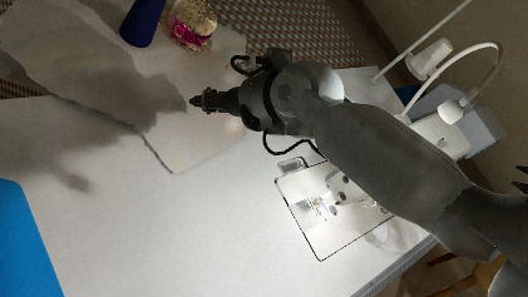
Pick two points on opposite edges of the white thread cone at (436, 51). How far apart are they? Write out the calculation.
Physical span ≈ 11.2 cm
Edge pixels: (414, 69), (450, 42)
Apparent span = √((450 − 414)² + (69 − 42)²) = 45 px
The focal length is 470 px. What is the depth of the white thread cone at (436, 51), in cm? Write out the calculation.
Distance from the camera = focal length × physical span ÷ apparent span = 470 × 11.2 ÷ 45 = 117.0 cm
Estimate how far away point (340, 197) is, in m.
0.88
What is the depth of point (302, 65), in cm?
61.7
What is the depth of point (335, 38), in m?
1.46
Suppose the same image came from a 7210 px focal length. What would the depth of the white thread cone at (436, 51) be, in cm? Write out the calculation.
Distance from the camera = focal length × physical span ÷ apparent span = 7210 × 11.2 ÷ 45 = 1794.5 cm
